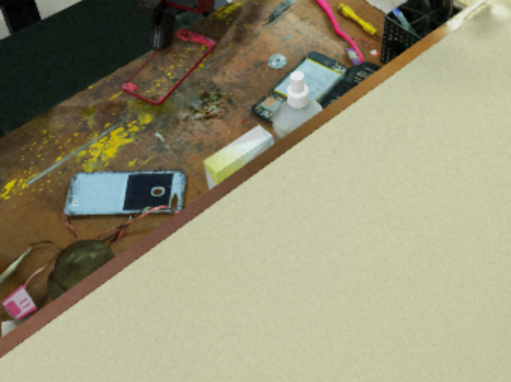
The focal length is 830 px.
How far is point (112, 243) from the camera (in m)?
1.058
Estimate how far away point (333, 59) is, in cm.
126.0
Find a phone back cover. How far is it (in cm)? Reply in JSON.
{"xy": [120, 198], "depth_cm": 110.0}
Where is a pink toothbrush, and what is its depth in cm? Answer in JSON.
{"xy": [360, 59], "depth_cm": 125.7}
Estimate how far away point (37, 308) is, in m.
0.981
